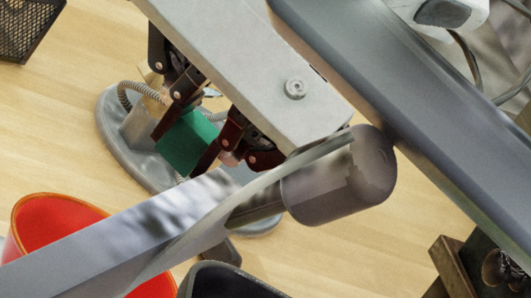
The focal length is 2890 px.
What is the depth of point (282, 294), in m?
1.529
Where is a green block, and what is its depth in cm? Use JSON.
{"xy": [186, 152], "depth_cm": 162.6}
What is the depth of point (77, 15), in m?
2.056
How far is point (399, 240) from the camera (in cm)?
206.9
